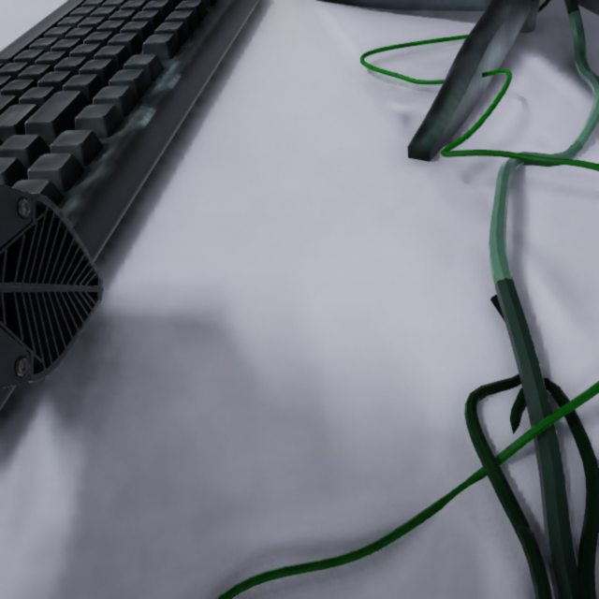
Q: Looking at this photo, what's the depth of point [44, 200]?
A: 15.6 centimeters
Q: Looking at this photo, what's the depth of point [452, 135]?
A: 27.2 centimeters
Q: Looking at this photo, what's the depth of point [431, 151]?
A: 25.7 centimeters
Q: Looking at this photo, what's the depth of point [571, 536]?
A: 13.2 centimeters
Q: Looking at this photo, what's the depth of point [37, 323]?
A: 15.6 centimeters
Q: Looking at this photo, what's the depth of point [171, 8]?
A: 38.7 centimeters
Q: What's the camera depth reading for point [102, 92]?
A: 28.1 centimeters
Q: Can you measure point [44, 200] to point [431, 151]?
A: 16.3 centimeters
